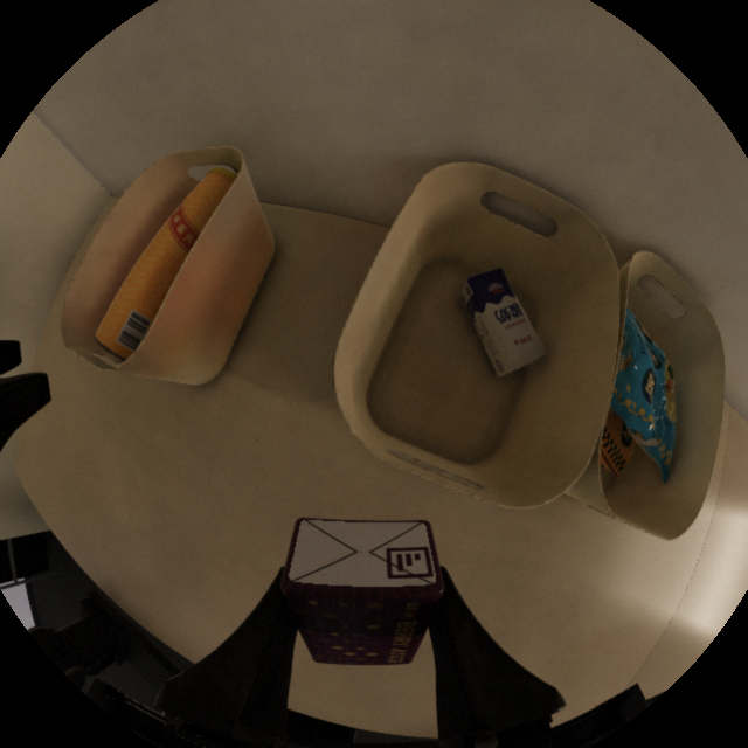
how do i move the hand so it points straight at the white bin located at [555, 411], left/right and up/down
right 15.2 centimeters; up 1.6 centimeters
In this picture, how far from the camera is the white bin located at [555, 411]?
20.9 centimeters
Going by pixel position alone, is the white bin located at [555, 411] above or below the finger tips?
above
